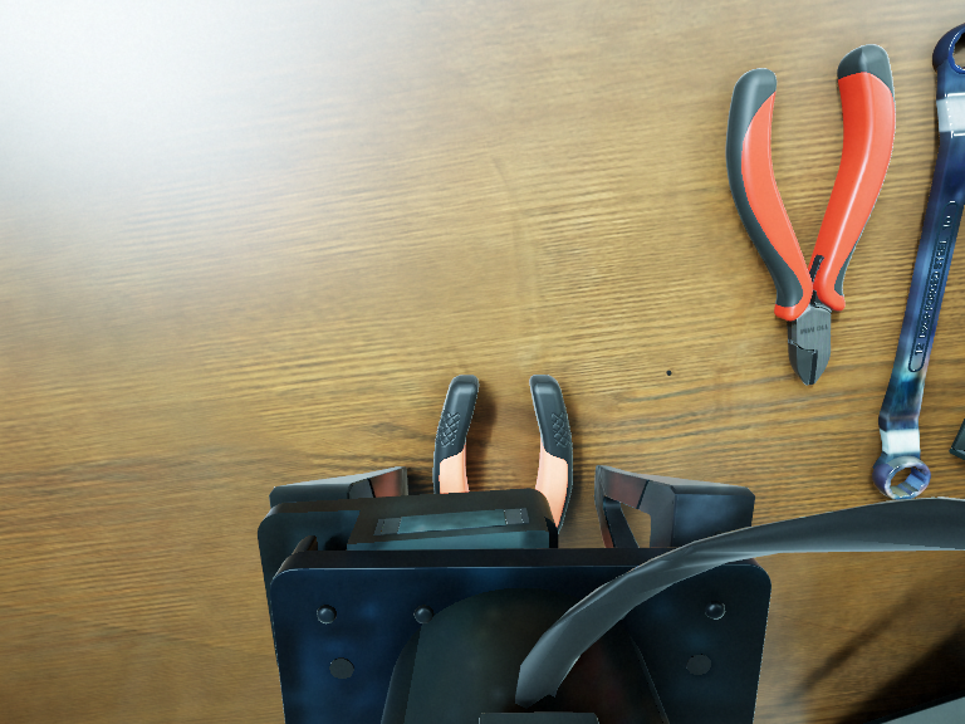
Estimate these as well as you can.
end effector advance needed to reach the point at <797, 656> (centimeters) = 0.9
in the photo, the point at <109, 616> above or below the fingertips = below
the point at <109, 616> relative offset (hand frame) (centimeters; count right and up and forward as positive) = -17.7, -6.8, 0.6
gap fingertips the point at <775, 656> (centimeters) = 16.0
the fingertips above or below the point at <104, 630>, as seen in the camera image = above
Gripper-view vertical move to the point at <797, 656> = down
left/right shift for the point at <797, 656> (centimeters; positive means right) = 14.0
